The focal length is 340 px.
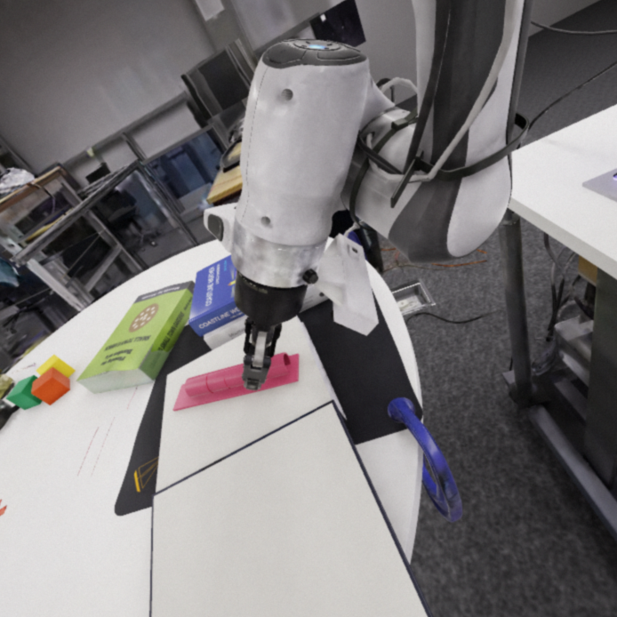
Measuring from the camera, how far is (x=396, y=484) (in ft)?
1.13

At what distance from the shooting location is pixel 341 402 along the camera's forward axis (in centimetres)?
43.5

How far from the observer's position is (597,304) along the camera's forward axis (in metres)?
0.54

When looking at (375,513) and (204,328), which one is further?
(204,328)

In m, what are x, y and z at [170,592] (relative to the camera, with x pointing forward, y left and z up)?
(0.319, 0.129, -0.264)

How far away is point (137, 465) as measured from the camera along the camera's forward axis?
501 millimetres

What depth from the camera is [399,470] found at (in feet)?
1.16

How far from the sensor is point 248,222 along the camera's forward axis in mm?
272

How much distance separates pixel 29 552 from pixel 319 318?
0.53 metres

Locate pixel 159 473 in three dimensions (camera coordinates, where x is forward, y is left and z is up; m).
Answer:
(0.411, 0.182, -0.200)

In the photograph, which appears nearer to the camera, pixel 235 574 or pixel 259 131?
pixel 259 131

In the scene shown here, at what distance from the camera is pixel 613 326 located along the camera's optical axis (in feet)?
1.72

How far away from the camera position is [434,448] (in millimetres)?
334

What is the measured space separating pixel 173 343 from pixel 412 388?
0.49m

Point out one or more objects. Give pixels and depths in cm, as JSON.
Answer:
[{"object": "green book", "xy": [138, 340], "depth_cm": 67.0}, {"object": "blue clamp", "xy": [447, 493], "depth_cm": 33.9}]

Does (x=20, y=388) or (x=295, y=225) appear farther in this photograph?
(x=20, y=388)

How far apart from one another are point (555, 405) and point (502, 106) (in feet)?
3.32

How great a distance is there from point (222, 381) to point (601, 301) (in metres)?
0.57
